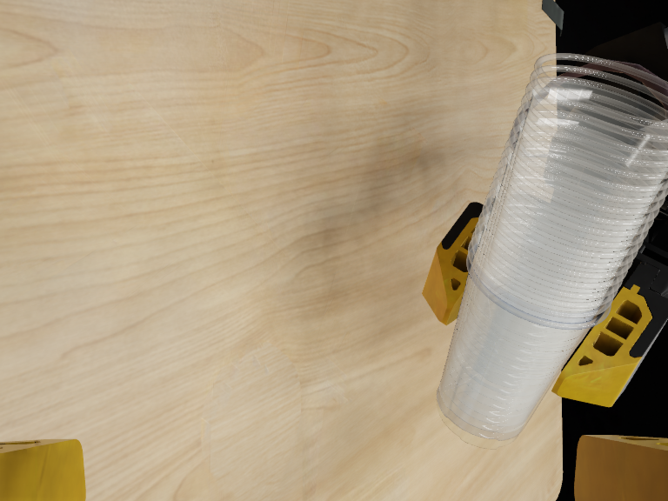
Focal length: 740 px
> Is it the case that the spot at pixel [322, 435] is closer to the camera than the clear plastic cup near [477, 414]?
No.
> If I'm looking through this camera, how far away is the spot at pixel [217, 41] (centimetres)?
38.0 centimetres.
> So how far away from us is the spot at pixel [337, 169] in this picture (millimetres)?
465 millimetres.
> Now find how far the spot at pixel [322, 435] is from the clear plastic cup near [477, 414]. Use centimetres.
13.3 centimetres.
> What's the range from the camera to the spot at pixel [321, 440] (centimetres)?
46.9 centimetres.
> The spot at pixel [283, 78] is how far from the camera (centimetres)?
42.1 centimetres.
